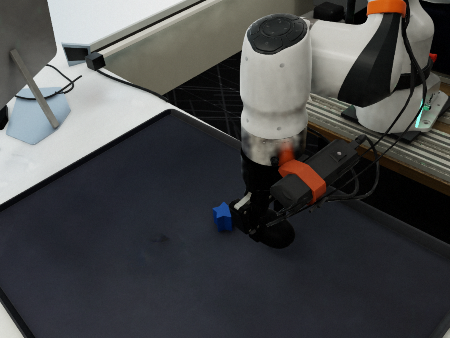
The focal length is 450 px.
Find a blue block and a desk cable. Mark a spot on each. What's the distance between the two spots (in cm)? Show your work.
Blue block: at (219, 213), depth ≈ 84.2 cm
Desk cable: at (132, 85), depth ≈ 133.8 cm
Offset in the image plane ≈ 39.6 cm
Depth offset = 133.8 - 84.2 = 49.6 cm
Total distance = √(offset in the image plane² + depth offset²) = √(39.6² + 49.6²) = 63.5 cm
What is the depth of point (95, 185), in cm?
102.2
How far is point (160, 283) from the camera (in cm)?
79.5
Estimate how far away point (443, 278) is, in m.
0.721
